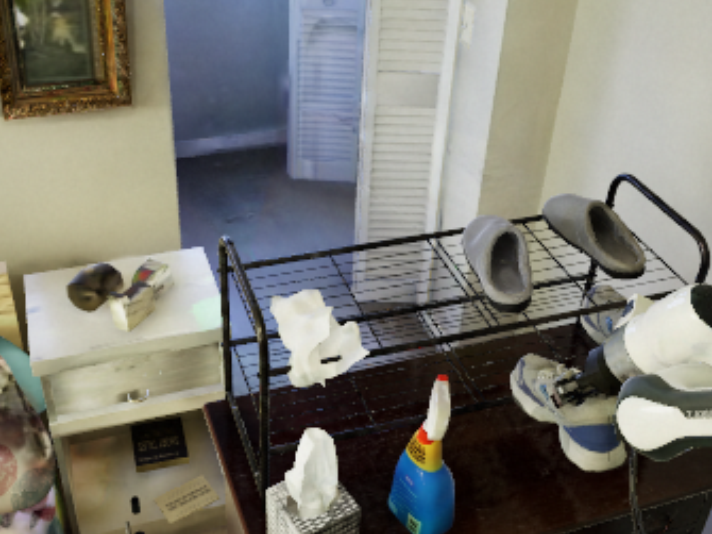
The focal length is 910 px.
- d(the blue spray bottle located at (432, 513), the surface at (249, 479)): 34 centimetres
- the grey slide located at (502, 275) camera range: 160 centimetres
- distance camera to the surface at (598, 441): 133 centimetres
